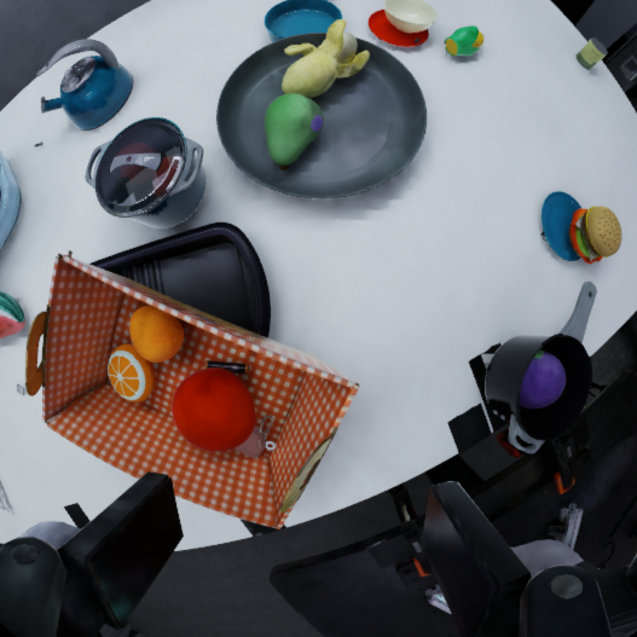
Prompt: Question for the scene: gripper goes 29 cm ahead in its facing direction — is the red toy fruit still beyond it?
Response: Nope

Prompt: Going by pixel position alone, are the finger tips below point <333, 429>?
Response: Yep.

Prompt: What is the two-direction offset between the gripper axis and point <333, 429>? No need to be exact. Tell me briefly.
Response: You'd move 1 cm to the right and 4 cm down.

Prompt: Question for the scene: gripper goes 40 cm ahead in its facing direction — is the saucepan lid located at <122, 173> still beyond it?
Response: Nope

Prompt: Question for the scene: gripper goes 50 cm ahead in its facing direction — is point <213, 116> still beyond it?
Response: Nope

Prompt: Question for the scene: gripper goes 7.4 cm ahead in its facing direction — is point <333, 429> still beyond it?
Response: Yep

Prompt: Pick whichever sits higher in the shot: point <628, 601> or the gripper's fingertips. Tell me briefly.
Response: In the shot, the gripper's fingertips appear higher than point <628, 601>.

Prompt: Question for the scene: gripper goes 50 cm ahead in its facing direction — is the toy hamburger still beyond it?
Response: Nope

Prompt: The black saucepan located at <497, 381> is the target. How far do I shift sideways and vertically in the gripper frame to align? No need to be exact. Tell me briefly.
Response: It's 19 cm to the right and 3 cm down.

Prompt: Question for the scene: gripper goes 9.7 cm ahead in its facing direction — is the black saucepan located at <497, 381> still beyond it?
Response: Yep

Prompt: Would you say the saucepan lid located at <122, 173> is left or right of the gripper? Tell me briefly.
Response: For the saucepan lid located at <122, 173>, it's left.

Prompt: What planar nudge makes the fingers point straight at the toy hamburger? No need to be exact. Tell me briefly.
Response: Jog 35 cm to the right and 13 cm up.

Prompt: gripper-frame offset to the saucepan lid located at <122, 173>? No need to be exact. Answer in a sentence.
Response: Shift 20 cm to the left, 18 cm up and 19 cm forward.

